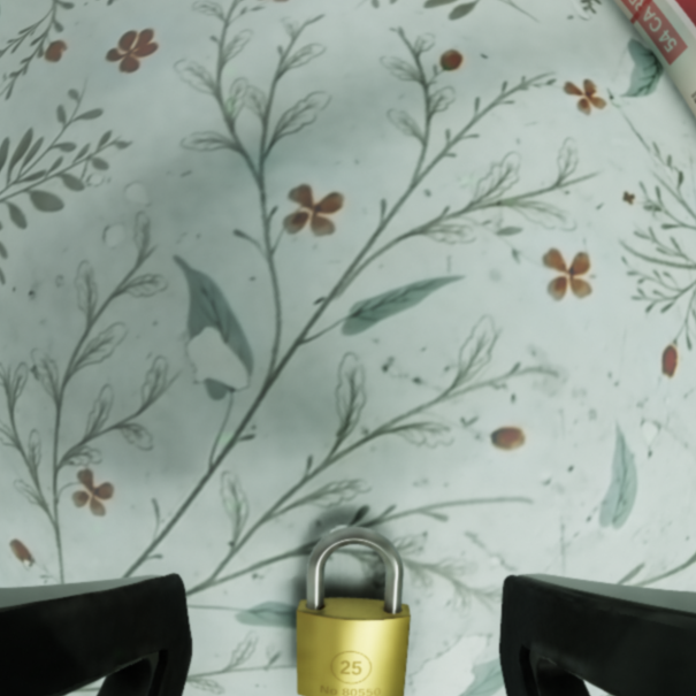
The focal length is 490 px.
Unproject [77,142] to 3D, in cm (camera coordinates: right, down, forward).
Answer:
(-7.5, -5.9, 11.3)

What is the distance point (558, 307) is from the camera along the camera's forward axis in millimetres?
107

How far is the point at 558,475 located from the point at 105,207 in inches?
5.13

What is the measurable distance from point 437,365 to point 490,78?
0.257ft

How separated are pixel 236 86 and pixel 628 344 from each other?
0.391 ft

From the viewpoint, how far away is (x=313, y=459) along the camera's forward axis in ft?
0.346

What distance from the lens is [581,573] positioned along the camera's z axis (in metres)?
0.102

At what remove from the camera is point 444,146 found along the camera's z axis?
0.364 ft

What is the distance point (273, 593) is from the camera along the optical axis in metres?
0.103

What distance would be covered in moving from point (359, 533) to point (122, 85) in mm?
133

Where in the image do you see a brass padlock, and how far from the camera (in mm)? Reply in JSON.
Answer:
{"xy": [357, 656], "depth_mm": 89}

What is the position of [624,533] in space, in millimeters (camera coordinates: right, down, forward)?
(70, 46, 103)

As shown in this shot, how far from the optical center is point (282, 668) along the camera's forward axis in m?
0.101

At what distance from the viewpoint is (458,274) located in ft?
0.355

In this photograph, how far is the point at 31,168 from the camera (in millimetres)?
113
